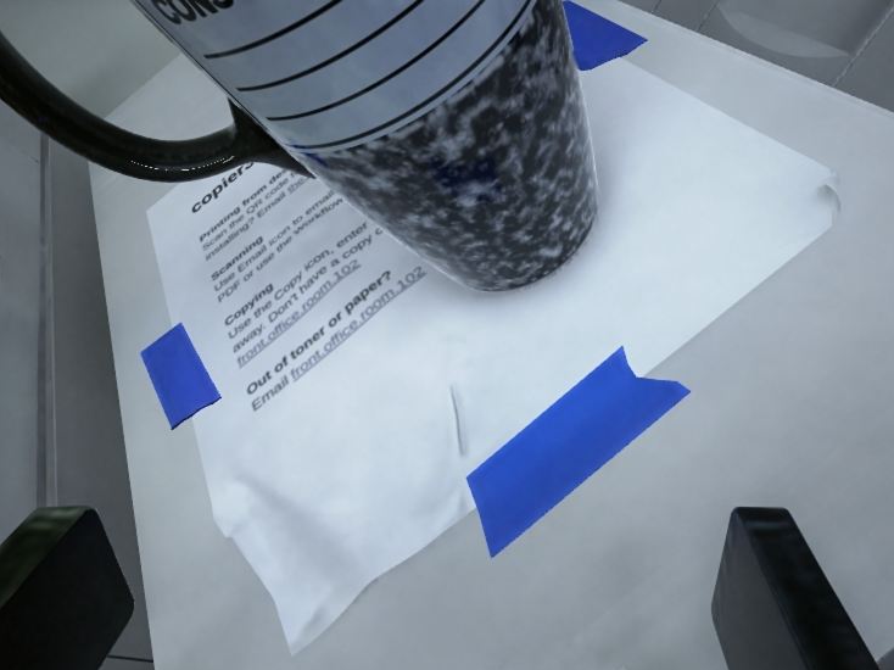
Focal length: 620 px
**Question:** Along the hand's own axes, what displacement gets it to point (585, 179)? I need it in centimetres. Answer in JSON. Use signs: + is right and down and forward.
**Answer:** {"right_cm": 3.6, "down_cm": -2.5, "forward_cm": 10.6}

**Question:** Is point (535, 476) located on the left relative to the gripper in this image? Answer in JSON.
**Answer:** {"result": false}

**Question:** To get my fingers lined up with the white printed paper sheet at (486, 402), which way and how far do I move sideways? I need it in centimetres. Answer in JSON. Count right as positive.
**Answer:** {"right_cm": 0.7}

